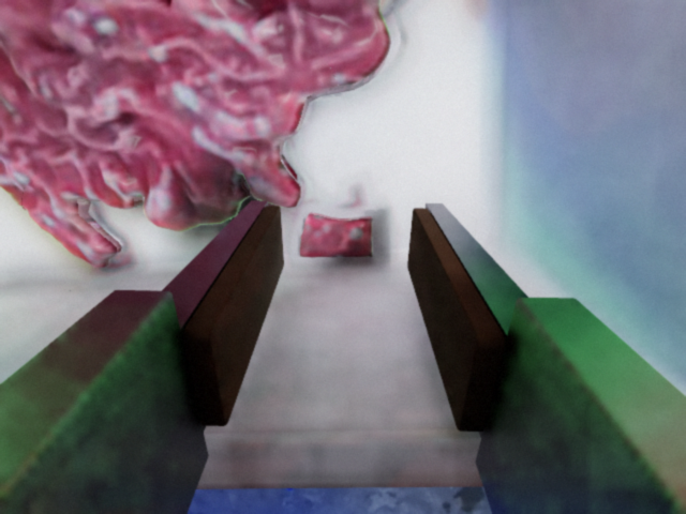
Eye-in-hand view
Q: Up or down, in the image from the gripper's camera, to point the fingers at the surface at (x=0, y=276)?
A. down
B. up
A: A
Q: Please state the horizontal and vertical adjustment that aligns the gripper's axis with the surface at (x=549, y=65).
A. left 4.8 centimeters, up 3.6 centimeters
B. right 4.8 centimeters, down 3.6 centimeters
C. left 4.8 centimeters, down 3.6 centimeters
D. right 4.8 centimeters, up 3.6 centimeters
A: D
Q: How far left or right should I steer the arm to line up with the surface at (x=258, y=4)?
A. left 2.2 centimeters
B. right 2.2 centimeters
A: A
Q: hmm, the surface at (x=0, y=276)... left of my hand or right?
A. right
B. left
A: B
